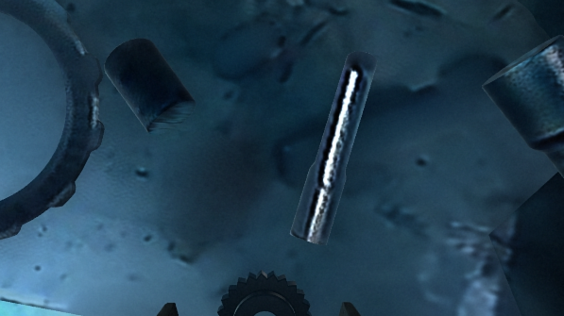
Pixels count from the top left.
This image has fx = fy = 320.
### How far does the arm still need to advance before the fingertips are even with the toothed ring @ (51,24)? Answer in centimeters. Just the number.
9.2

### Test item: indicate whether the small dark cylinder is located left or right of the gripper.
left

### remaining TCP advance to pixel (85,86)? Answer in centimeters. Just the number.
7.5

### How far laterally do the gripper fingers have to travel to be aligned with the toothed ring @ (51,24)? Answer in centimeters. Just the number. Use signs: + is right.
-9.4

